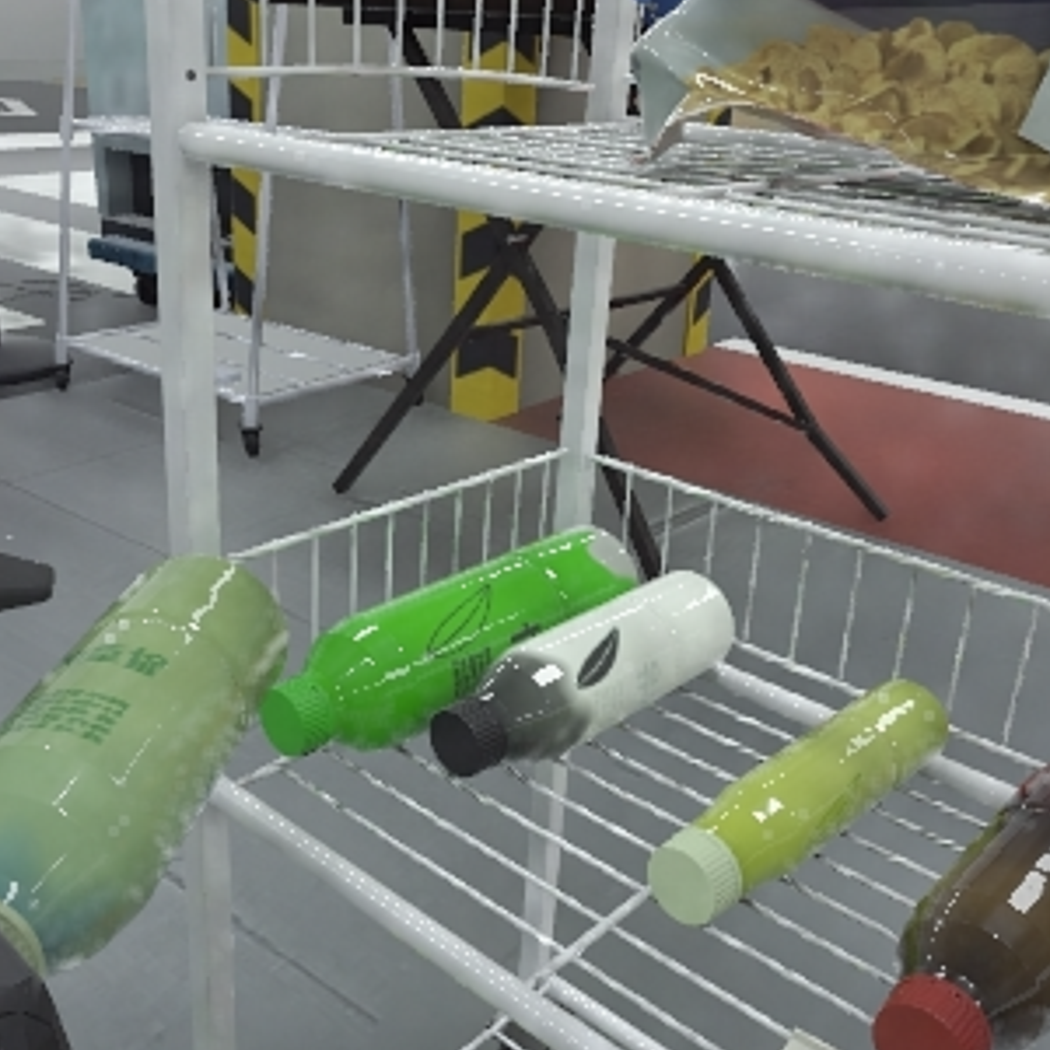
> Do you know how wide the white bottle located at x=603, y=687 is?
1.9 inches
> depth of the folding table located at x=785, y=379
74.5 inches
> ok so the pale green plastic bottle located at x=89, y=806 and the white bottle located at x=603, y=687, which one is further away from the camera in this shot
The white bottle
> Which object has the greater depth, the light green bottle located at x=796, y=813 or the white rack located at x=701, y=222?
The light green bottle
